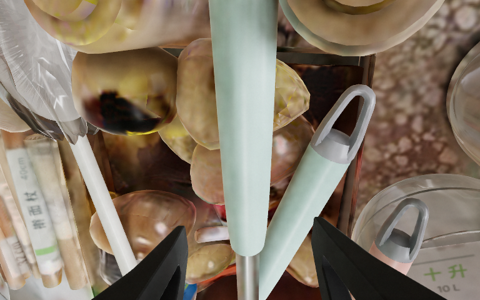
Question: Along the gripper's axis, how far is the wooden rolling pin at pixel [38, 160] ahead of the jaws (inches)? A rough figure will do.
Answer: 7

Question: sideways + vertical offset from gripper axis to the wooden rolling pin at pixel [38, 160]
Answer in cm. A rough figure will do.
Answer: 22 to the left and 6 down

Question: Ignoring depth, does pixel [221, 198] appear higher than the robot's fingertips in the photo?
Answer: Yes.

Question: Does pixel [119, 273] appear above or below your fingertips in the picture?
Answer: Below.

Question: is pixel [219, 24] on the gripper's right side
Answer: No.

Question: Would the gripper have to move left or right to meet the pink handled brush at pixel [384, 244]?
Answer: right

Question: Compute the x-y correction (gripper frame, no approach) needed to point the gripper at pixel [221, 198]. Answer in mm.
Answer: 17 to the left and 39 down

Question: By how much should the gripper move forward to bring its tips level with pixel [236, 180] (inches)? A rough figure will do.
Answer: 1

